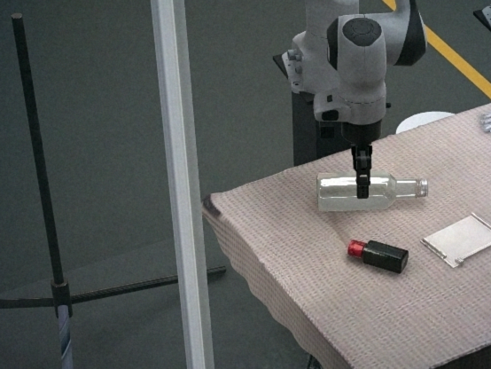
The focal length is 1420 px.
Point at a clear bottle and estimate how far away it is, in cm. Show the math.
Pixel: (332, 196)
Edge pixels: (316, 192), (422, 188)
Span in pixels = sqrt((422 - 316)**2 + (192 - 188)**2) = 106 px
Real span ~ 20.3 cm
Distance = focal length * real span / span in pixels = 1420 * 20.3 / 106 = 271.9 cm
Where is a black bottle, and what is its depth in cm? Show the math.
Pixel: (398, 255)
Edge pixels: (362, 250), (406, 263)
Span in pixels = sqrt((406 - 362)**2 + (263 - 250)**2) = 46 px
Real span ~ 8.3 cm
Distance = focal length * real span / span in pixels = 1420 * 8.3 / 46 = 256.2 cm
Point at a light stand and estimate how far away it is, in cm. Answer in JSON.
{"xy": [60, 301], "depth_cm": 323.2}
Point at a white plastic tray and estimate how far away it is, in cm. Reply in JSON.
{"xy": [463, 244], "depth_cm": 260.9}
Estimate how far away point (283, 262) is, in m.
2.573
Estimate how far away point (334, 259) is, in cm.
257.9
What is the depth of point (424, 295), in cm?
249.7
